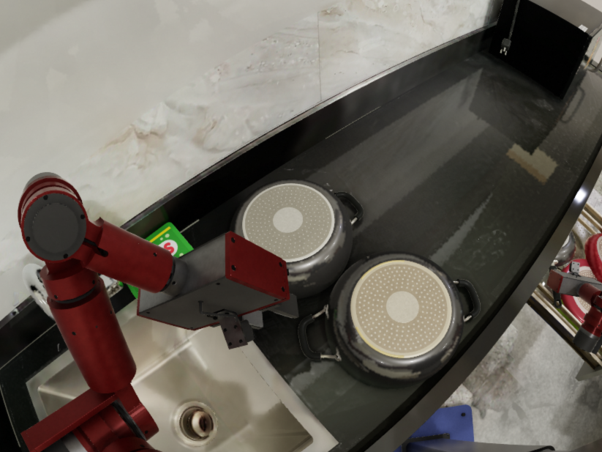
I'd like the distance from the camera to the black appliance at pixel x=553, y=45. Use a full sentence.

The distance between the lens and the black appliance at pixel x=553, y=45 is 77.7 centimeters.

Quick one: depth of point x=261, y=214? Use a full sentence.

Point x=261, y=214 sits 60.5 centimeters from the camera.

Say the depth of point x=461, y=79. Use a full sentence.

The estimated depth of point x=461, y=79 from the camera is 93.4 centimeters.

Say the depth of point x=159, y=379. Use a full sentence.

From where the picture was taken, point x=159, y=379 is about 75.0 centimeters away.

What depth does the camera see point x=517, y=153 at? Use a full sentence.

From the viewpoint of this photo, point x=517, y=153 is 76.3 centimeters away.

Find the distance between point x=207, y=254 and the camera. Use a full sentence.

The range from the camera to point x=207, y=254 is 30.3 centimeters.

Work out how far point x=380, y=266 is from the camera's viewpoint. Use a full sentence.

Point x=380, y=266 appears at a camera distance of 54.4 centimeters.

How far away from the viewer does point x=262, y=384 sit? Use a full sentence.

From the look of it, point x=262, y=384 is 73.9 centimeters from the camera.

